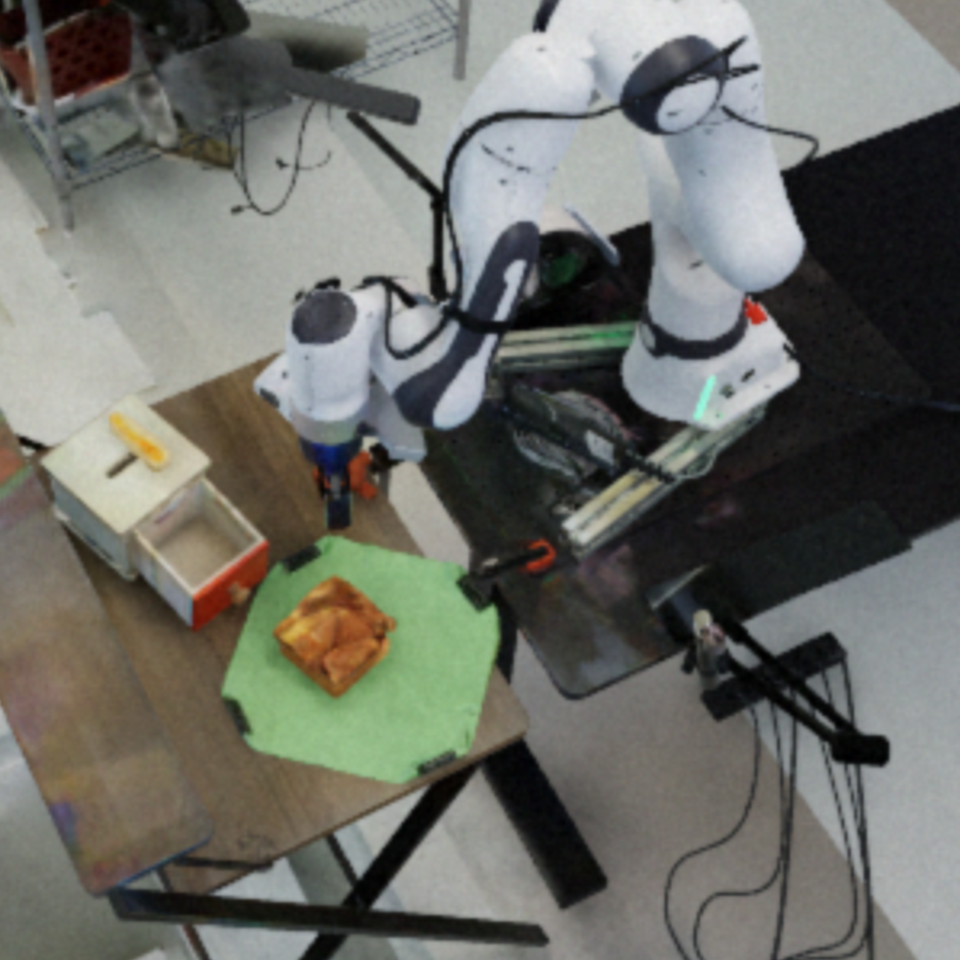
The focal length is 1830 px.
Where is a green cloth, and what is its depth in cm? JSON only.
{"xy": [451, 621], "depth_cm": 218.9}
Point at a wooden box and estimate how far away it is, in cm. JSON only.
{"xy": [91, 473], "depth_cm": 219.1}
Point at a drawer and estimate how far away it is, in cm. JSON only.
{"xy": [226, 547], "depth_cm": 224.2}
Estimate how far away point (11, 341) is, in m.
3.363
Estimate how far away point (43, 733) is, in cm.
196.7
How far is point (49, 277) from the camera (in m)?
3.460
